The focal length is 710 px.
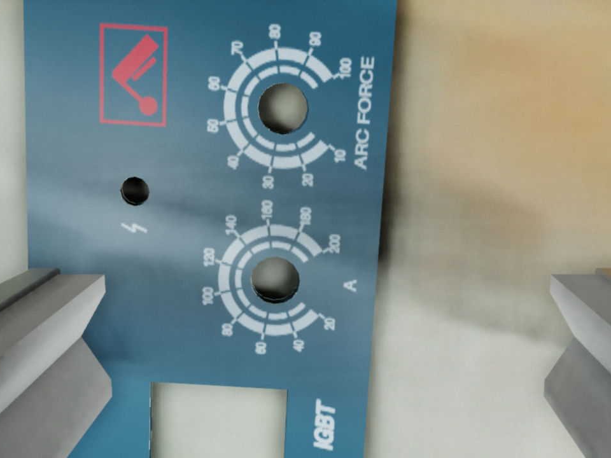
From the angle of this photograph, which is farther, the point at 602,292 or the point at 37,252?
the point at 37,252

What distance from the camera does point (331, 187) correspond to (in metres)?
0.12

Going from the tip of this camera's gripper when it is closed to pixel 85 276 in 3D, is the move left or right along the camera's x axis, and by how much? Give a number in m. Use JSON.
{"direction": "left", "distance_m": 0.039}

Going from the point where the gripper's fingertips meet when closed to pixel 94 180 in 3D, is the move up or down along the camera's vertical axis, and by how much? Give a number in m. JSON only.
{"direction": "up", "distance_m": 0.024}

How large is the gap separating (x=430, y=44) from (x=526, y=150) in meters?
0.03

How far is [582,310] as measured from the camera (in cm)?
9.8

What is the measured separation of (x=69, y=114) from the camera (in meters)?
0.12

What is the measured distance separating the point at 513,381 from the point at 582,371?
0.091 ft

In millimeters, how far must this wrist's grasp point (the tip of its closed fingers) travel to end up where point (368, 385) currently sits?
18

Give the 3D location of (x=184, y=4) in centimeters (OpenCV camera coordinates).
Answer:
(-2.0, -3.7, 11.9)

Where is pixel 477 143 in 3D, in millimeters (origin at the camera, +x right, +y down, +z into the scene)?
(31, -15, 126)

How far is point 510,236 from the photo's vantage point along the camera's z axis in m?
0.13

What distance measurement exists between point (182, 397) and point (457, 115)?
0.07m

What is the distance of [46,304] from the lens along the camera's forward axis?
0.10 meters

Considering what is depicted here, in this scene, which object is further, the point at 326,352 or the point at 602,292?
the point at 326,352

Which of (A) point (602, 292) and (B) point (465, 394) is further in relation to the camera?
(B) point (465, 394)

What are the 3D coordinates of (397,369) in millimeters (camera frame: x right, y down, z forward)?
(17, 27, 134)

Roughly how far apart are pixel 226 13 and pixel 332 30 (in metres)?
0.02

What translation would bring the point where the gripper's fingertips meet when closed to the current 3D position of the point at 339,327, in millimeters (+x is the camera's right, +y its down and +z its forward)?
(2, 2, 1)

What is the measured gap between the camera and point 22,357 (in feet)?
0.28

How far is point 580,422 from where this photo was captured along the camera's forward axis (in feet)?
0.33

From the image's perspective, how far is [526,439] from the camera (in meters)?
0.14

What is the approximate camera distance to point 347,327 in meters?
0.13

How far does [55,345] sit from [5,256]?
0.133 ft

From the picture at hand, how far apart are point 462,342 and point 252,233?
0.146 feet
